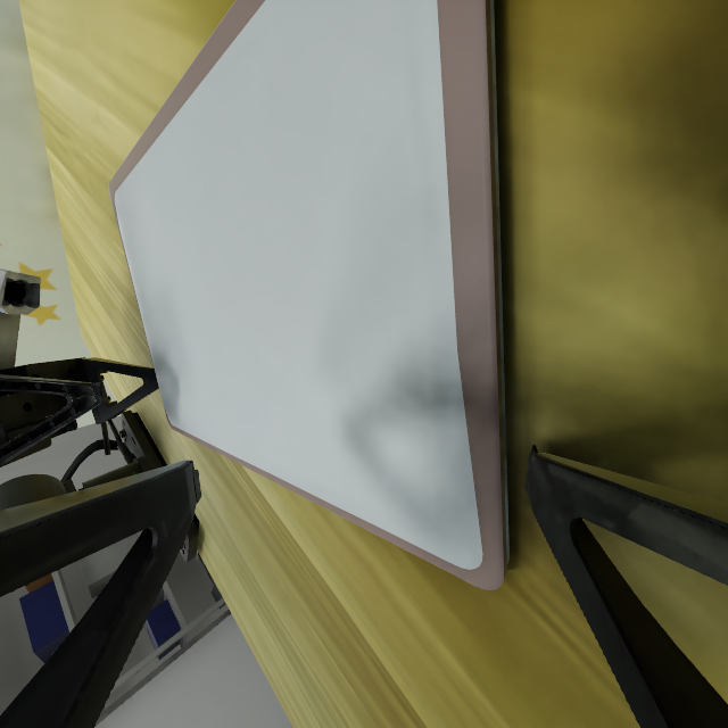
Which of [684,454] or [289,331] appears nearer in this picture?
[684,454]

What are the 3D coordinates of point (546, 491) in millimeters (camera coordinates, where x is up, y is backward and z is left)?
(-33, -82, -46)

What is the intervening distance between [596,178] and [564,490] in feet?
0.236

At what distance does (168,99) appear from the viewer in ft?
0.541

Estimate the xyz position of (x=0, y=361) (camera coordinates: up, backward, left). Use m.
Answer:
(0.002, -0.252, 0.285)

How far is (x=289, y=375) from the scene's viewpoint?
0.144 m

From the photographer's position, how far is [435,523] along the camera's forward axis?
107 millimetres

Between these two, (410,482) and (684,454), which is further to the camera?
(410,482)

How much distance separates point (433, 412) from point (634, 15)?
0.096m

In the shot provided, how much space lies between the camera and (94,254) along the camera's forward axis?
0.381 meters

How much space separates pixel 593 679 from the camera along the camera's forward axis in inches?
3.97

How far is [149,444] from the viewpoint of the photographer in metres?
0.395

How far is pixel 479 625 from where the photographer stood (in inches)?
4.96

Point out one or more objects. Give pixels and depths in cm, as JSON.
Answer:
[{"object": "silver laptop", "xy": [262, 302], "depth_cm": 14.6}]

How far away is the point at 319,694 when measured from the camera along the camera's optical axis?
0.246 meters

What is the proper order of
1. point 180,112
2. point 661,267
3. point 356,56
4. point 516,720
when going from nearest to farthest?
point 661,267 → point 356,56 → point 516,720 → point 180,112

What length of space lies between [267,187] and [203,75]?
6.7 cm

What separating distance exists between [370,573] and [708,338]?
0.165 metres
